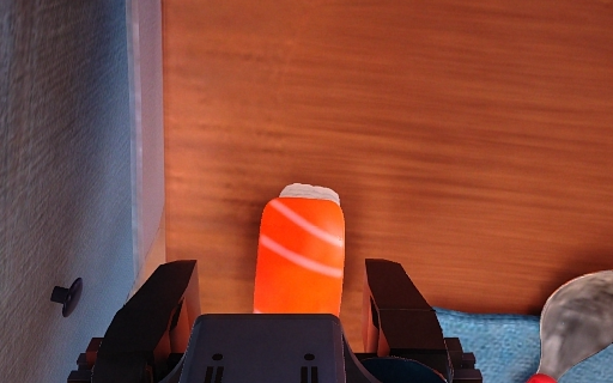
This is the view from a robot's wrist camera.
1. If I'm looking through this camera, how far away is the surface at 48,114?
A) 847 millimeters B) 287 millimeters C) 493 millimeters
B
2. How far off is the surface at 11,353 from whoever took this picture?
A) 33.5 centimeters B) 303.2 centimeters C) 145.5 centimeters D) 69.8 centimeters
A
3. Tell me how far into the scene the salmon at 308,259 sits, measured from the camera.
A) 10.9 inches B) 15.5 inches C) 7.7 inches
C
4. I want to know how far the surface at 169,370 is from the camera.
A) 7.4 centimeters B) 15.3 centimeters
B
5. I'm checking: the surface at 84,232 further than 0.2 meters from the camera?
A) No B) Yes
B
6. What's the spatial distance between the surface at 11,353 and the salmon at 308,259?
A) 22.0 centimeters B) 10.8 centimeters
A
